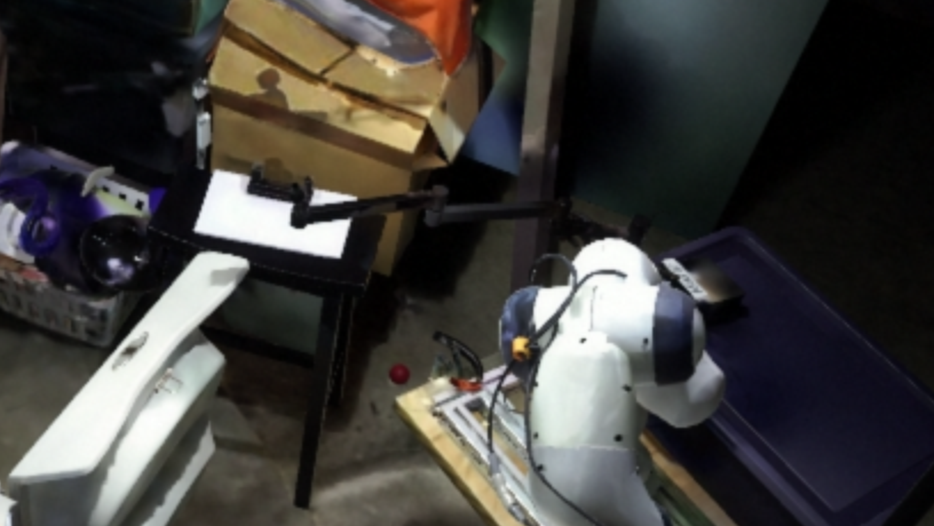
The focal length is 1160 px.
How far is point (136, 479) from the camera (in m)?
1.792
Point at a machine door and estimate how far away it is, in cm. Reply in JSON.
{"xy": [129, 488], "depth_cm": 179.0}
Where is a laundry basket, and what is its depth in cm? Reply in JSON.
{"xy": [88, 261], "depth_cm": 268.4}
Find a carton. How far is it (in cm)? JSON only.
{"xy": [374, 72], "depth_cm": 241.1}
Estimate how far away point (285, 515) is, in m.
2.678
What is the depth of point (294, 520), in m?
2.674
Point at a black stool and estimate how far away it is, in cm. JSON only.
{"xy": [170, 220], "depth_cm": 231.1}
